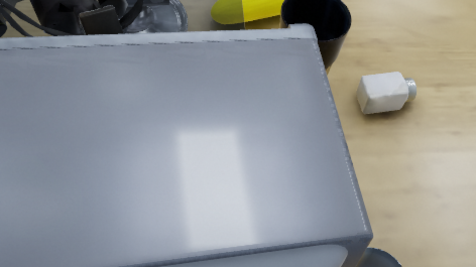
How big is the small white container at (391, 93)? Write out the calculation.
Physical span ~ 6.4 cm
Edge pixels: (357, 95), (408, 89)
Span in the image = sqrt((408 - 357)**2 + (95 - 89)**2) = 51 px
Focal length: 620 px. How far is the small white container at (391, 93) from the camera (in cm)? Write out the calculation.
Depth = focal length * physical span / span in the image = 620 * 6.4 / 51 = 77.8 cm
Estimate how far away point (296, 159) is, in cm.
42.8
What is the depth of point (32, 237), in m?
0.364
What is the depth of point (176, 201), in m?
0.393
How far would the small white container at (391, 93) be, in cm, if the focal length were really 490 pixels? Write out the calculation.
Depth = focal length * physical span / span in the image = 490 * 6.4 / 51 = 61.5 cm
